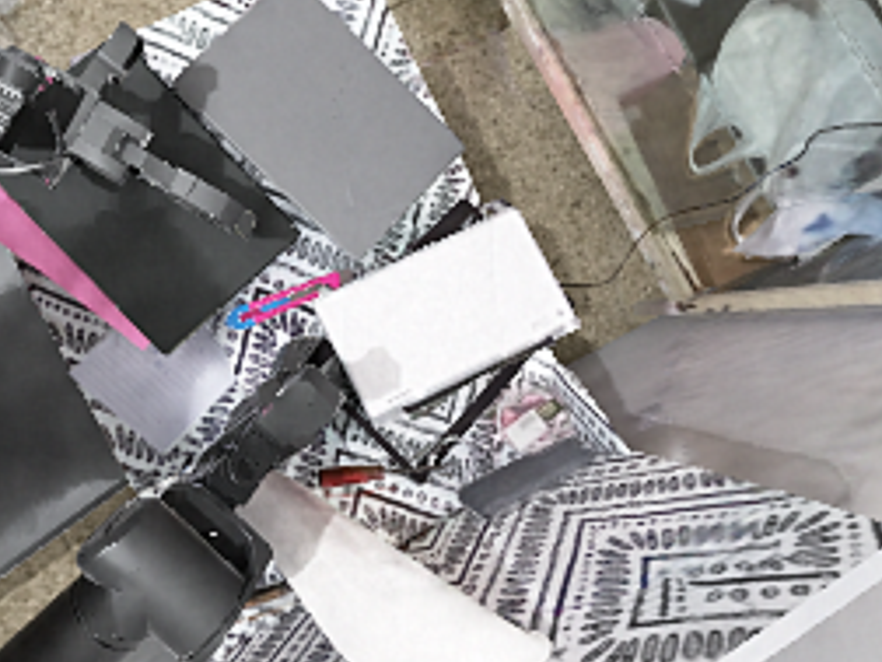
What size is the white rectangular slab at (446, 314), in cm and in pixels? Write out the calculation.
Physical size ≈ 31.0 cm
Edge pixels: (343, 366), (545, 265)
Apparent size = √((545 - 343)² + (366 - 265)²) = 226 px
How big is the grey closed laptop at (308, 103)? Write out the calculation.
Physical size ≈ 32.4 cm
Edge pixels: (229, 24), (410, 206)
Apparent size = √((410 - 229)² + (206 - 24)²) = 257 px
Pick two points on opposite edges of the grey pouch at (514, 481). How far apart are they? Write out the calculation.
Physical size ≈ 17.6 cm
Edge pixels: (465, 506), (587, 445)
Apparent size = √((587 - 465)² + (506 - 445)²) = 136 px
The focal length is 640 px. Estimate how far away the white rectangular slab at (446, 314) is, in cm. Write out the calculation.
Depth = focal length × physical size / apparent size = 640 × 31.0 / 226 = 87.8 cm
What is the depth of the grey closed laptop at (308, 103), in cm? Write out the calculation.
Depth = focal length × physical size / apparent size = 640 × 32.4 / 257 = 80.7 cm
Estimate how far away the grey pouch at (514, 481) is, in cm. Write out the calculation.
Depth = focal length × physical size / apparent size = 640 × 17.6 / 136 = 82.8 cm
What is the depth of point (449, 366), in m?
0.844
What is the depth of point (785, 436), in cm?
82.0
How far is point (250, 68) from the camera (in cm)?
81.0
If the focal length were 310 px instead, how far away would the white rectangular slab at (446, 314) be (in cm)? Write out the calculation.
Depth = focal length × physical size / apparent size = 310 × 31.0 / 226 = 42.5 cm
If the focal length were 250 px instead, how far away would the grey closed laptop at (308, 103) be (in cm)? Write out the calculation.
Depth = focal length × physical size / apparent size = 250 × 32.4 / 257 = 31.5 cm
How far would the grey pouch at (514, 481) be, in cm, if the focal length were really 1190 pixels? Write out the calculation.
Depth = focal length × physical size / apparent size = 1190 × 17.6 / 136 = 154.0 cm
